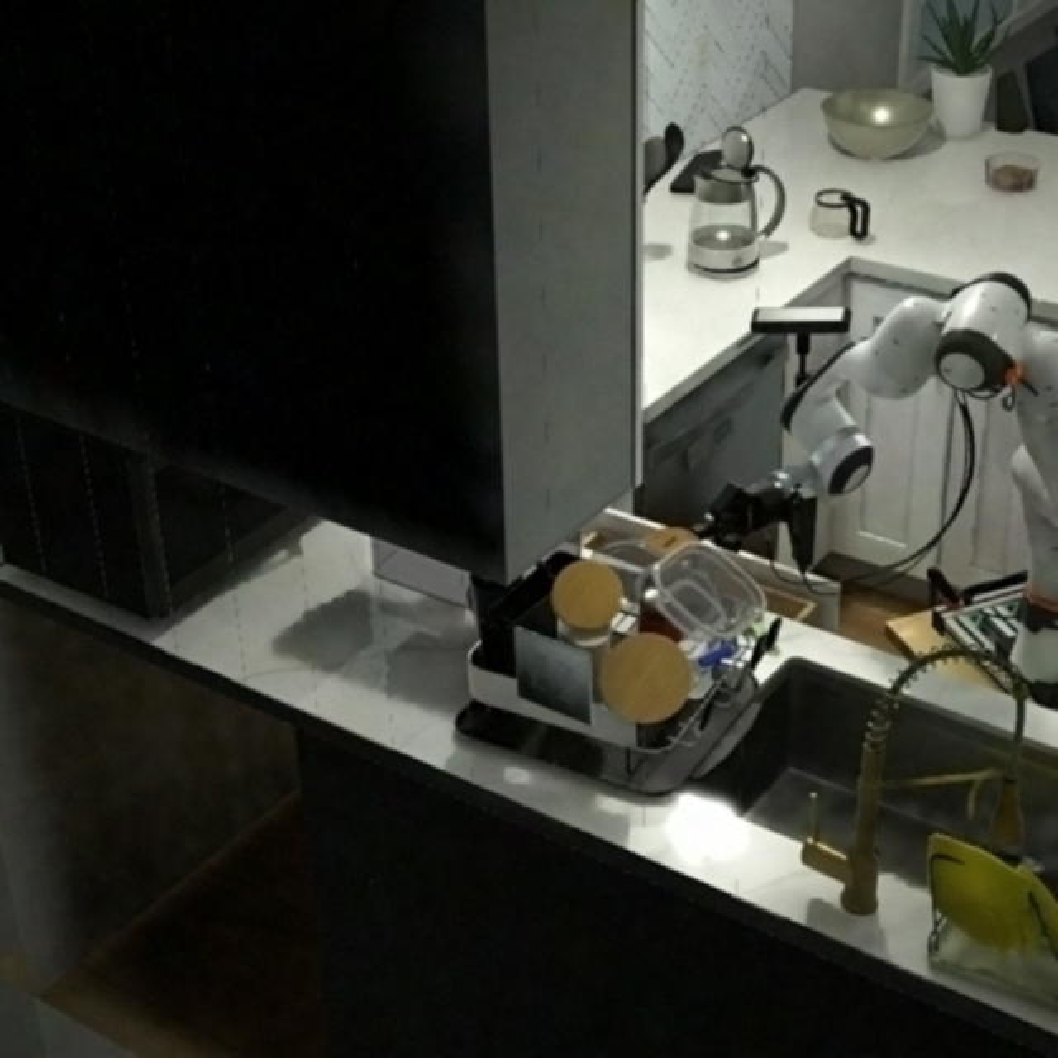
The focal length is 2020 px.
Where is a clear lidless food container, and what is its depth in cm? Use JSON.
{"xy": [719, 586], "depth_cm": 305.2}
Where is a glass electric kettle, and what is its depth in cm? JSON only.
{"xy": [724, 200], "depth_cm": 433.9}
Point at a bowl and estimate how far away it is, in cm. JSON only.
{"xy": [878, 129], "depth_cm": 490.2}
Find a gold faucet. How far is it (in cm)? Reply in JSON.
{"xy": [865, 880], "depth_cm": 265.8}
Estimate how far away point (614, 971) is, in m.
2.981
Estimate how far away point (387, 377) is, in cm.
267.0
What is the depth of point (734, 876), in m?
2.760
